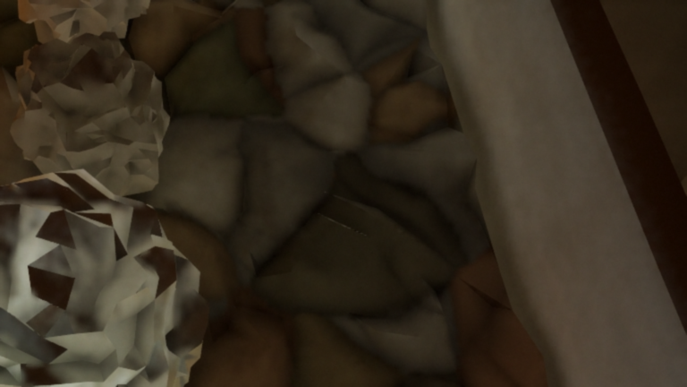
Which one is deeper in the image, the spot at pixel 684,312 or the spot at pixel 663,128? Reply in plain English.
I think the spot at pixel 663,128.

How far from the camera would you say the spot at pixel 640,81 is? Answer in inches. Reply in plain English.
It's 24.4 inches away.

Tell which is farther away: the spot at pixel 117,86 or the spot at pixel 305,159. Reply in plain English.
The spot at pixel 305,159 is the more distant one.

What's the distance from my viewpoint to the spot at pixel 437,44? Answer in inches. Reply in plain English.
Maybe 13.6 inches.

